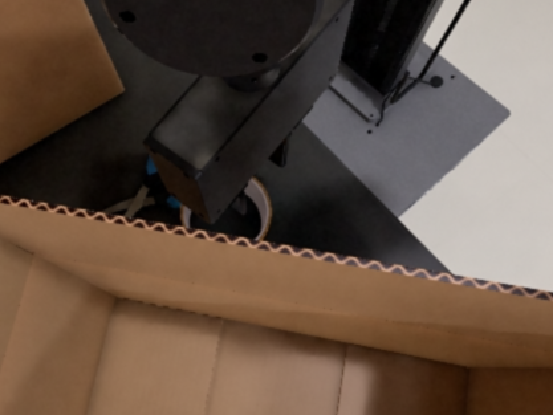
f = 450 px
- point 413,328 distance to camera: 27.6 centimeters
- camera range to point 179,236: 15.6 centimeters
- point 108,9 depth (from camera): 12.5 centimeters
